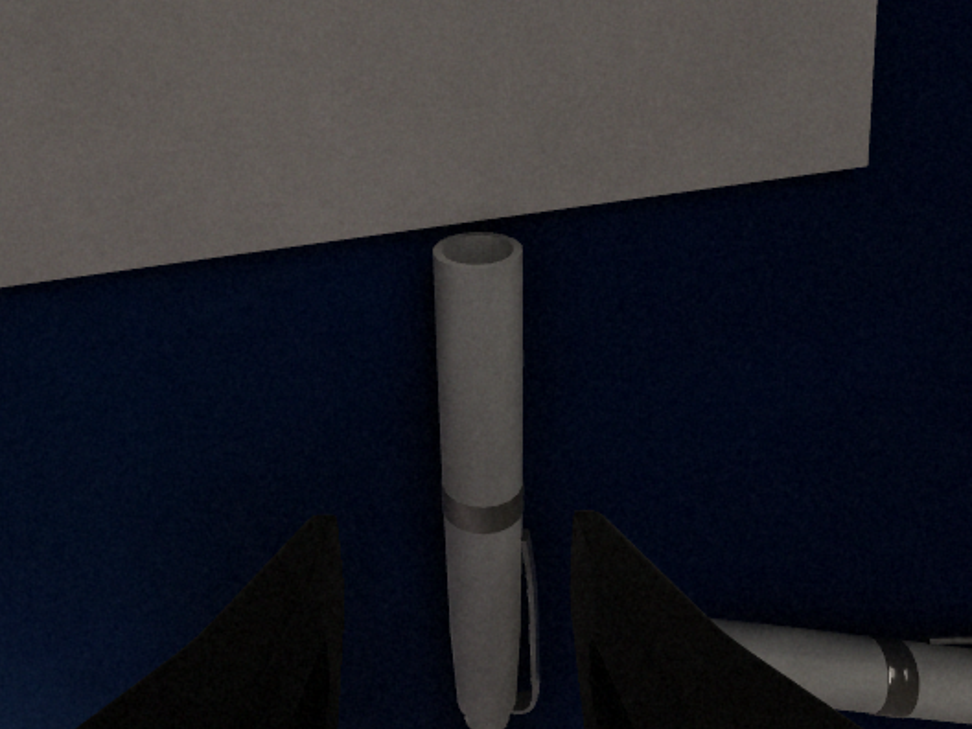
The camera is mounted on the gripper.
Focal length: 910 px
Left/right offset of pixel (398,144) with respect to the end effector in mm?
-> Left by 8 mm
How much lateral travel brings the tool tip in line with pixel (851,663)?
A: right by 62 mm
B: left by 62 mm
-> A
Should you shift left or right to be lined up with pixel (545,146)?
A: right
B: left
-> A
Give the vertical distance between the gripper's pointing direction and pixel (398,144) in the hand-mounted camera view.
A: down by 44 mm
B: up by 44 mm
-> B
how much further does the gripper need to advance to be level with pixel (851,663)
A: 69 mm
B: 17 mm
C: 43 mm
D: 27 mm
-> B
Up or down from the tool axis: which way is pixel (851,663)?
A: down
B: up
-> A
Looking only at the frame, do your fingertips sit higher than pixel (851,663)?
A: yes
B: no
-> A
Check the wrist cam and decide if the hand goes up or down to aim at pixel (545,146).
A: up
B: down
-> A
